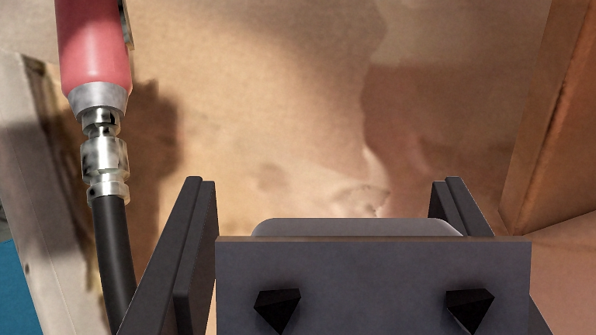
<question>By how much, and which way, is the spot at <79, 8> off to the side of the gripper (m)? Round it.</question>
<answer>left by 0.09 m</answer>
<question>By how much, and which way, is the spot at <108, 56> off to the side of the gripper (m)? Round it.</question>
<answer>left by 0.08 m</answer>
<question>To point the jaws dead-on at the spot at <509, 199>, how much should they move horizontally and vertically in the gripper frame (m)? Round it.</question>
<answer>right by 0.09 m, then down by 0.07 m</answer>
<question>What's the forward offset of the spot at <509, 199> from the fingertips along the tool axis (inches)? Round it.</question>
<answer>approx. 4 in</answer>
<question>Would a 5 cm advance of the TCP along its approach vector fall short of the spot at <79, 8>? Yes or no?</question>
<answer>yes</answer>
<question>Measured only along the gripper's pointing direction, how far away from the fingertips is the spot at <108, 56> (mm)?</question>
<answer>approx. 92 mm</answer>
